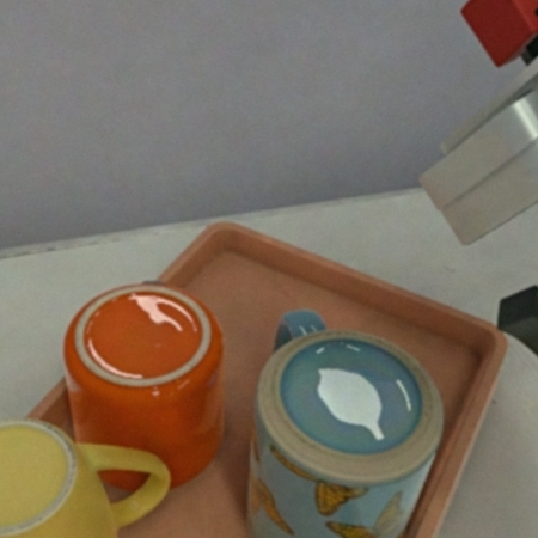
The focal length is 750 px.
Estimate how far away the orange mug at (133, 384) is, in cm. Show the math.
Actual size ≈ 8.2 cm
Opposite edges: (66, 384), (223, 384)
Size in the image = 223 − 66 = 157 px
Distance = focal length × actual size / size in the image = 750 × 8.2 / 157 = 39.2 cm
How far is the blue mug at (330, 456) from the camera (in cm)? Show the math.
Actual size ≈ 8.0 cm
Opposite edges: (252, 430), (422, 488)
Size in the image = √((422 − 252)² + (488 − 430)²) = 180 px
Distance = focal length × actual size / size in the image = 750 × 8.0 / 180 = 33.3 cm
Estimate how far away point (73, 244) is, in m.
0.614
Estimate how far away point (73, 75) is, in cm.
55.7
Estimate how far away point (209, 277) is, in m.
0.542
